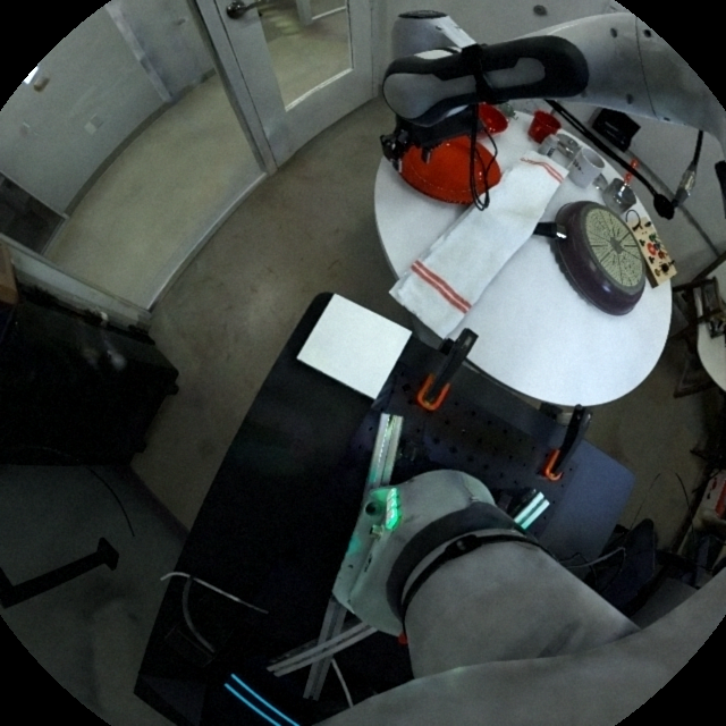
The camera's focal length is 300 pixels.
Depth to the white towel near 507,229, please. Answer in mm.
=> 549 mm
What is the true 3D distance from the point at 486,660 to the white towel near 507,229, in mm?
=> 672 mm
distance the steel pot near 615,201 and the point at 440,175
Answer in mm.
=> 521 mm
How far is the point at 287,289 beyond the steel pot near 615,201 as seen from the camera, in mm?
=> 804 mm
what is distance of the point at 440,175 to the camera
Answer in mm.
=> 593 mm
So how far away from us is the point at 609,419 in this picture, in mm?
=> 1204 mm
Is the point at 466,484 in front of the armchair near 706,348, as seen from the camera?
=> Yes
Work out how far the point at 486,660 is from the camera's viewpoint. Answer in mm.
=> 80 mm
